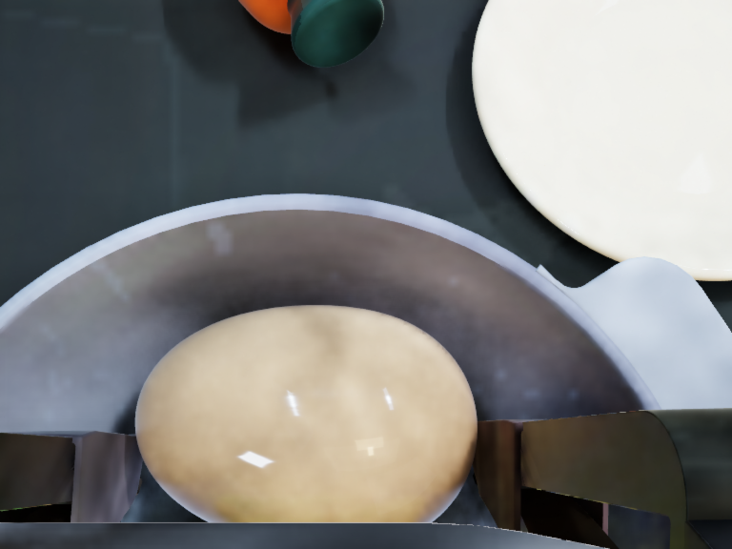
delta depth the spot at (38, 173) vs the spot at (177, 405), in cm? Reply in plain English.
5.7 cm.

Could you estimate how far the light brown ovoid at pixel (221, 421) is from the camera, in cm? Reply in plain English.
Somewhere near 12.4 cm.

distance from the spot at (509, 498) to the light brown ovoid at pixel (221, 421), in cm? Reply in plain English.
Straight line: 4.7 cm.

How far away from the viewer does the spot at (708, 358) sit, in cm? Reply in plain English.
Approximately 11.9 cm.

